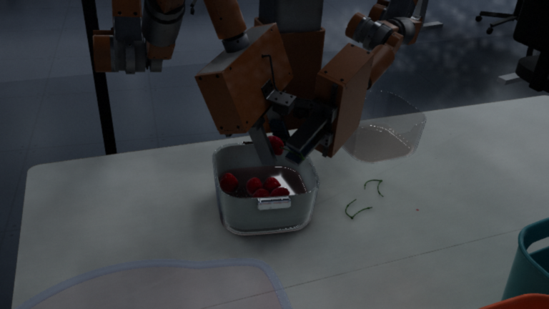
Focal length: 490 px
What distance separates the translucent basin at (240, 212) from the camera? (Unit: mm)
690mm

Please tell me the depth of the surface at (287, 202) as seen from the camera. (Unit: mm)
681mm

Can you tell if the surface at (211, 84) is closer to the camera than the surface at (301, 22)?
Yes

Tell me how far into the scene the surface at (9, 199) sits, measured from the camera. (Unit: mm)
2000mm

